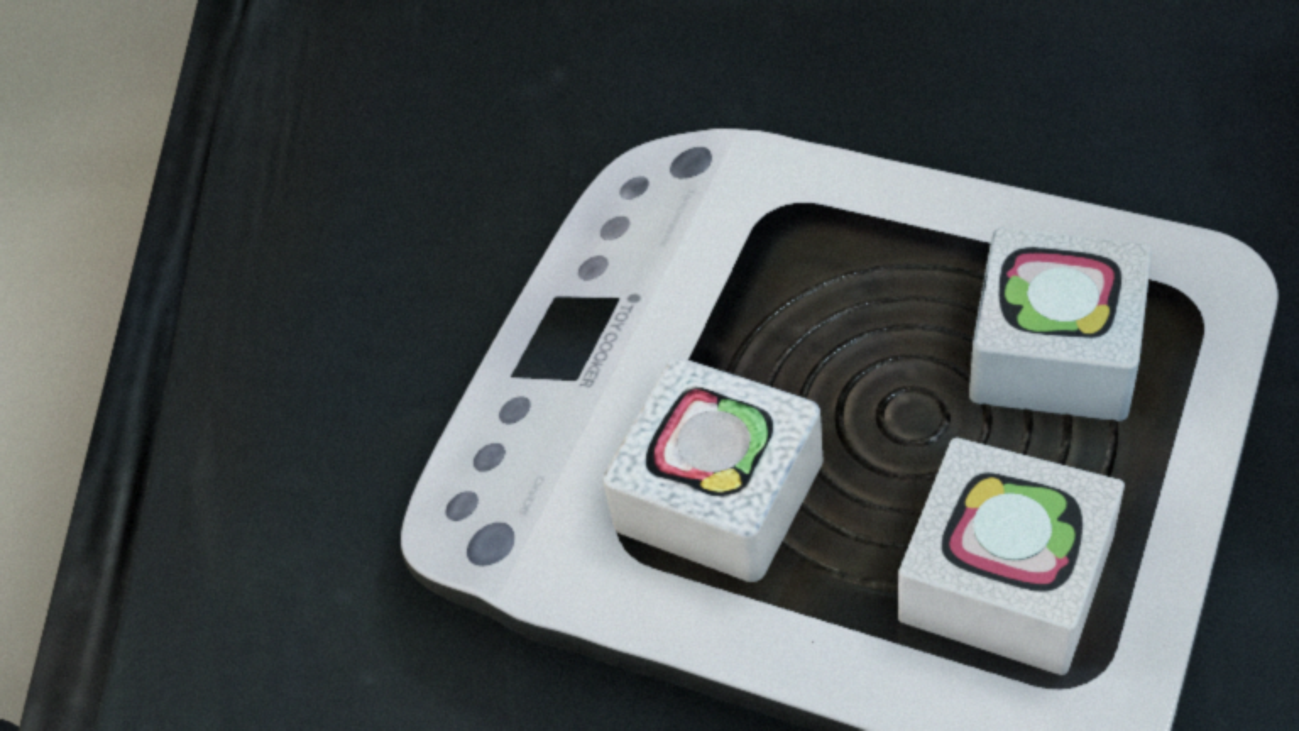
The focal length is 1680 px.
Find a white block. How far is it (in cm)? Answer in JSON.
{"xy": [1025, 342], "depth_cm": 37.3}
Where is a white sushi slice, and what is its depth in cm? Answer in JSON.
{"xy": [1015, 533], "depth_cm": 34.3}
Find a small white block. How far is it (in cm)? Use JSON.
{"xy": [711, 427], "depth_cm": 36.8}
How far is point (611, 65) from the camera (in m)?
0.52
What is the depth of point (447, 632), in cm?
40.8
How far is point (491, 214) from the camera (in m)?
0.49
